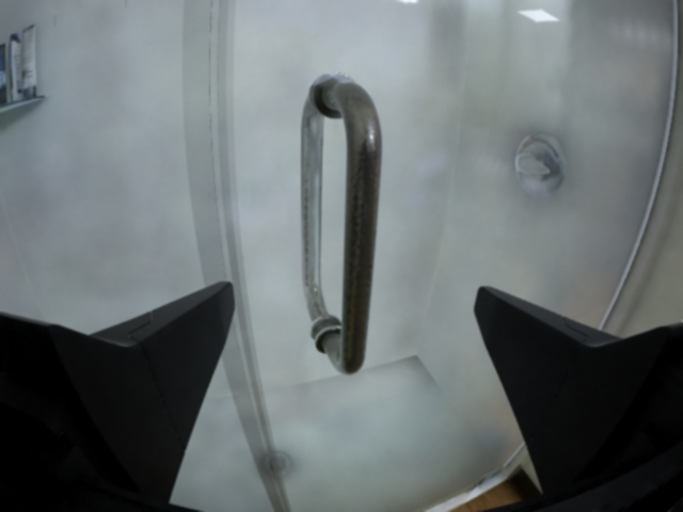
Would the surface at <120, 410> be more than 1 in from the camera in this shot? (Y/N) Y.
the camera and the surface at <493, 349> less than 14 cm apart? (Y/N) Y.
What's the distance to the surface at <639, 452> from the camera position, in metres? 0.036 m.
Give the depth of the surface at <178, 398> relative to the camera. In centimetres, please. 7.0 cm.
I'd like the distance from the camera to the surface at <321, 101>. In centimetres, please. 19.1 cm.
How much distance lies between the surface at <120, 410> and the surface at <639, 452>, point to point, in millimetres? 102 mm.
